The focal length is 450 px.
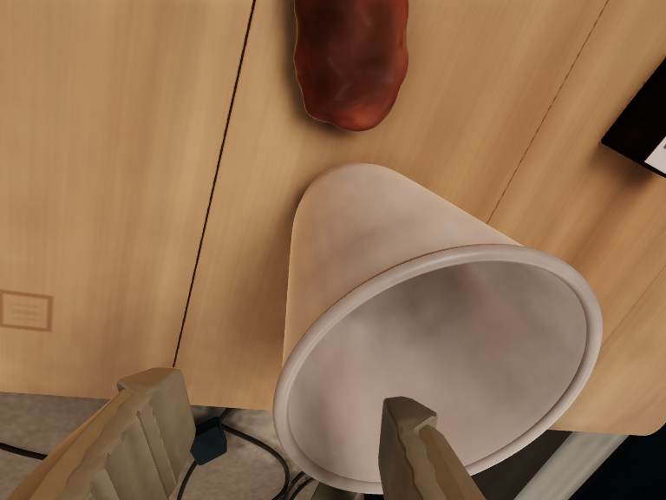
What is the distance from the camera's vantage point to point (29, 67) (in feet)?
0.574

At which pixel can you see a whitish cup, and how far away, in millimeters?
(424, 312), 215 millimeters

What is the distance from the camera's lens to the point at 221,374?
28.1 cm

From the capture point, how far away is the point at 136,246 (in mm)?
224

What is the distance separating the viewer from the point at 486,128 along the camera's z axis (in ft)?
0.751

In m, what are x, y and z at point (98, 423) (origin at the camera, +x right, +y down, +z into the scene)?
(-0.053, 0.039, 0.101)

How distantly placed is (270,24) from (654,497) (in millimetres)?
693

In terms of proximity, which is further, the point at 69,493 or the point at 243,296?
the point at 243,296

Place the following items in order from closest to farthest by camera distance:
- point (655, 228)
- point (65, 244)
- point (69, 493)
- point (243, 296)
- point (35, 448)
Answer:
point (69, 493)
point (65, 244)
point (243, 296)
point (655, 228)
point (35, 448)

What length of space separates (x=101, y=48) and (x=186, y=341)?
158 millimetres

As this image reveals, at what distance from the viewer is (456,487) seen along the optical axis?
0.093 meters

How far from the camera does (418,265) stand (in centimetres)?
10.9

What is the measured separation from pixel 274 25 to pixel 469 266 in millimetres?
131

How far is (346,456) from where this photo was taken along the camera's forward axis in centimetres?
16.1

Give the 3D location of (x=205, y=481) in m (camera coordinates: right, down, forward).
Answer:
(-0.306, 0.552, 1.068)

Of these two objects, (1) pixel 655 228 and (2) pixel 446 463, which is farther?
(1) pixel 655 228

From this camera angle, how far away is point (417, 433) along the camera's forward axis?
0.345 feet

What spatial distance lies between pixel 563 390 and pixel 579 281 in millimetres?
52
